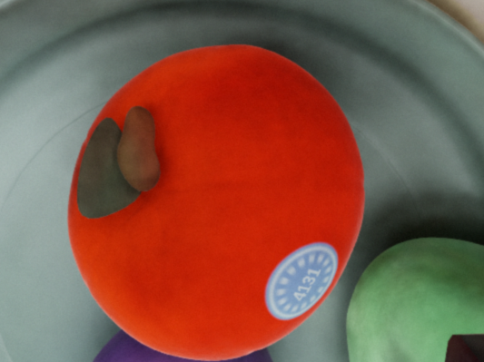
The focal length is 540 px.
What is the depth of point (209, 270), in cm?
11.9
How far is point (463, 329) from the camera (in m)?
0.15
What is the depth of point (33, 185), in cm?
19.7
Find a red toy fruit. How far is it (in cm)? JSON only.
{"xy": [262, 185], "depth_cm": 11.6}
